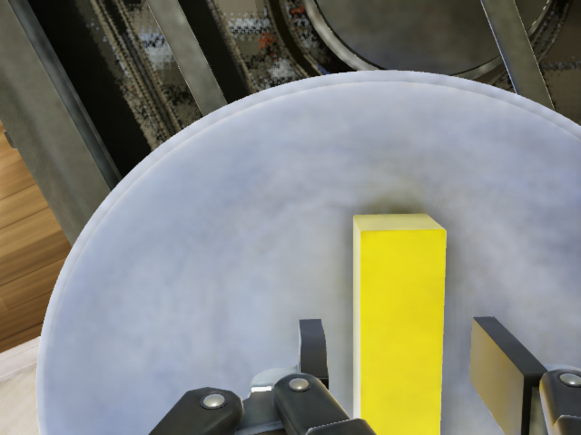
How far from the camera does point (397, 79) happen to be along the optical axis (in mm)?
117

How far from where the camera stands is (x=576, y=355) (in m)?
0.174

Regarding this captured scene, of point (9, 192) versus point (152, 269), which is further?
point (9, 192)

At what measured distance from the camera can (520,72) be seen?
0.179 meters

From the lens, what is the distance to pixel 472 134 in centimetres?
15.1

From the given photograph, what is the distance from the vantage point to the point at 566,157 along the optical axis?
13.4 cm

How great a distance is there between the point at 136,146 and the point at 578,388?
18.2 cm

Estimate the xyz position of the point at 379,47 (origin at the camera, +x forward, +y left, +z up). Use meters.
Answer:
(0.213, -0.036, 0.068)

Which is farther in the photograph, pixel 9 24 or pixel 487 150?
pixel 9 24

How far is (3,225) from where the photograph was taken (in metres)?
1.173

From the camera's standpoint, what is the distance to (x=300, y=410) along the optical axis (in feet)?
0.355

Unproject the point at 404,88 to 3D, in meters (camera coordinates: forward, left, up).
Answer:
(0.126, -0.027, 0.031)

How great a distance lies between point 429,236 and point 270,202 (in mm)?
56

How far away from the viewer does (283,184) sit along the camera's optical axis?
18.2 centimetres

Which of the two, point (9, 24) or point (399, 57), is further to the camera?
point (399, 57)

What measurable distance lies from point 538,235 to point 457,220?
0.026 metres

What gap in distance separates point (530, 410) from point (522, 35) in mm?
119
